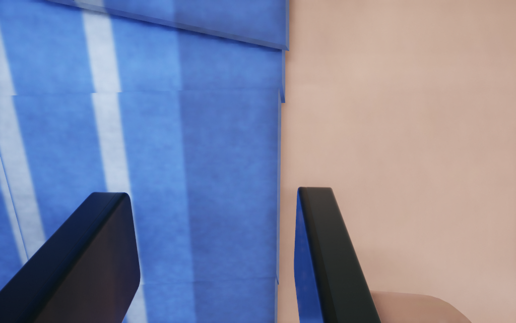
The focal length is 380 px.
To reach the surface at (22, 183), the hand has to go left.
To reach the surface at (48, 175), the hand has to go left.
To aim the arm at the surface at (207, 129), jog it 0.5cm to the left and 1.6cm up.
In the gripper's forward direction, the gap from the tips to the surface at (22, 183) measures 2.8cm.
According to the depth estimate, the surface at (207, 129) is 10.4cm from the camera.
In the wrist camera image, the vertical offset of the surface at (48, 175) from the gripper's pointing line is 0.3cm up.
